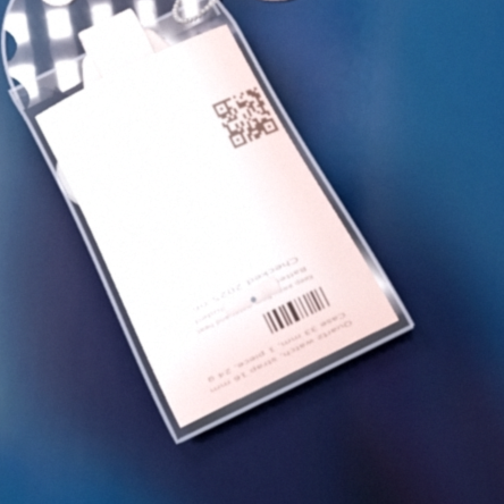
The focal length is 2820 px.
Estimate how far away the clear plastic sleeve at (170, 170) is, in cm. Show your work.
Physical size ≈ 6.4 cm
Edges: (75, 219), (286, 113)
Size in the image = sqrt((286 - 75)^2 + (219 - 113)^2) = 236 px
Distance = focal length * physical size / size in the image = 2820 * 6.4 / 236 = 76.5 cm
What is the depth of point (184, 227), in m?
0.746
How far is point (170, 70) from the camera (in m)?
0.757
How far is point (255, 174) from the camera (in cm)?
74.9
